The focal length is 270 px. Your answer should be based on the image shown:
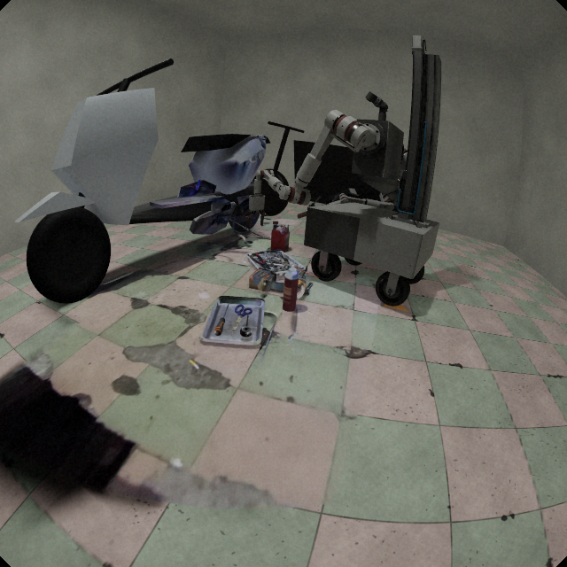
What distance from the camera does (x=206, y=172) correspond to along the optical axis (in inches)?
64.56

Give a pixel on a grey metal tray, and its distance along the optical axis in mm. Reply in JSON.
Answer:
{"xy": [256, 324], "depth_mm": 1017}

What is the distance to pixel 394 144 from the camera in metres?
1.126

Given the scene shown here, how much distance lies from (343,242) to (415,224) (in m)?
0.354

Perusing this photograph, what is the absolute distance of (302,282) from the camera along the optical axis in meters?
1.252

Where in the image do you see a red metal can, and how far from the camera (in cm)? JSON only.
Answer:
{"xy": [280, 241], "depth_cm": 178.6}

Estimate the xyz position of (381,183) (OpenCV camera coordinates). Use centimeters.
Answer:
(47.4, -48.2, 119.4)

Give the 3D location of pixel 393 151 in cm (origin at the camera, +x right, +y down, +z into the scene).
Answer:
(53.7, -64.5, 113.7)

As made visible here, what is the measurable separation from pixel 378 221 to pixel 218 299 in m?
0.761

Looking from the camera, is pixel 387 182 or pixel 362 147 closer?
pixel 362 147

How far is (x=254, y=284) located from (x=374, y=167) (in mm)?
791

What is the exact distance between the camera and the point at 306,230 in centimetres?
130.6

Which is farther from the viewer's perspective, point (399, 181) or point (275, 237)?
point (275, 237)

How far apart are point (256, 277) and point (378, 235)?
1.922ft

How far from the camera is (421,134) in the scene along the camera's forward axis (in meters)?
1.006

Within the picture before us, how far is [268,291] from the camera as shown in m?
1.282

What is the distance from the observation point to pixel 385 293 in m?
1.206

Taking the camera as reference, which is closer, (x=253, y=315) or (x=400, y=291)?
(x=253, y=315)

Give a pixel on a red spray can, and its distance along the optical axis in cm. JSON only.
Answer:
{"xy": [290, 299], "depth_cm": 110.1}

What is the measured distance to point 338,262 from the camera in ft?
4.408
